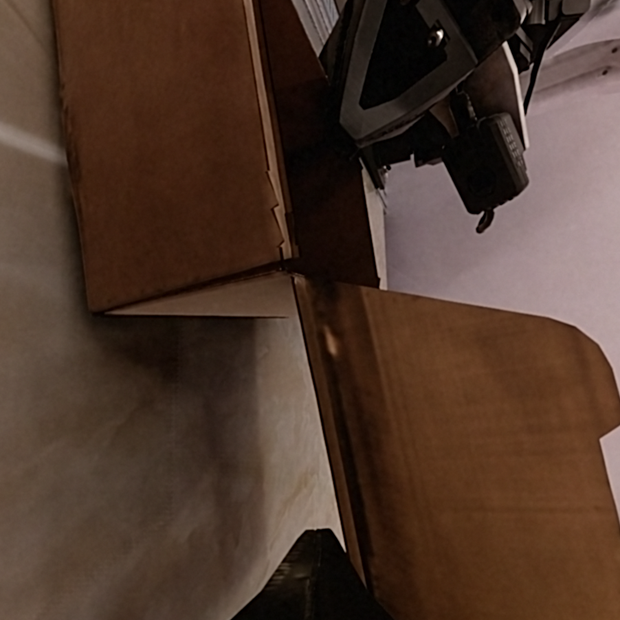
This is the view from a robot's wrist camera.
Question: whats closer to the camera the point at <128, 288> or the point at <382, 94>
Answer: the point at <128, 288>

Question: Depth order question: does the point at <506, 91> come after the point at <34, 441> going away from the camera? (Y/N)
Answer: Y

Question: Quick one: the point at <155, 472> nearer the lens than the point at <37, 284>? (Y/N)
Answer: N

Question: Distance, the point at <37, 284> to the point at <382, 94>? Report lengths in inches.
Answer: 7.2 inches

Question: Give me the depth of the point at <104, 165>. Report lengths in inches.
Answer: 3.1 inches

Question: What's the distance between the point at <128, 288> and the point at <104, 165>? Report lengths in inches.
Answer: 1.3 inches

